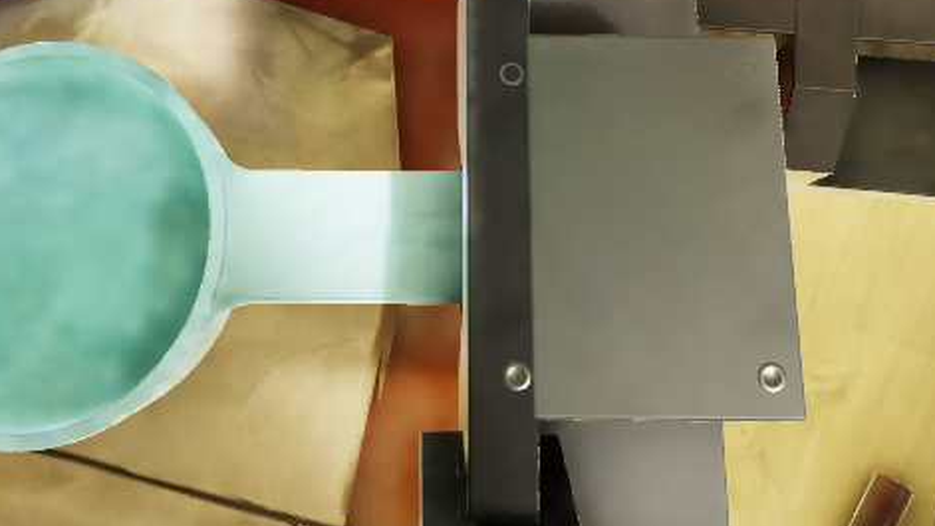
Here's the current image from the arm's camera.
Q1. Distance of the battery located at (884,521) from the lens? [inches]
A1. 12.4in

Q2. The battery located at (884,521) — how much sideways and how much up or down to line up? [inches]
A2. right by 6.5in / down by 5.3in

